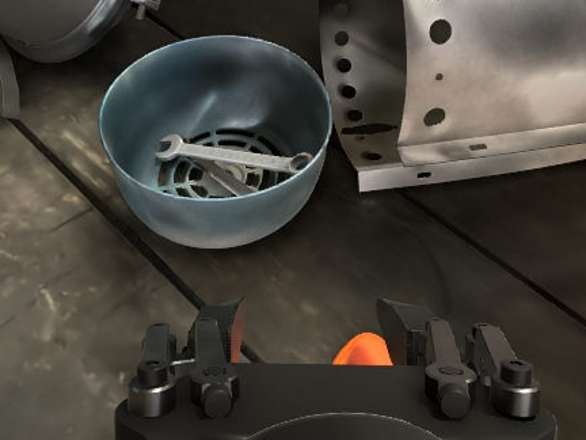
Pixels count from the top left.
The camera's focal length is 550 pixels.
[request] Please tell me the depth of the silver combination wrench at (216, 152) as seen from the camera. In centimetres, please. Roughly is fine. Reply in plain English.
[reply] I'd estimate 36 cm.
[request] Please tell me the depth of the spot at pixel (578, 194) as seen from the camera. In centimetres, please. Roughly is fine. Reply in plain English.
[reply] I'd estimate 38 cm.
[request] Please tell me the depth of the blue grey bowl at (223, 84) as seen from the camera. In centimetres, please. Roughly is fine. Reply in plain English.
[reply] I'd estimate 40 cm.
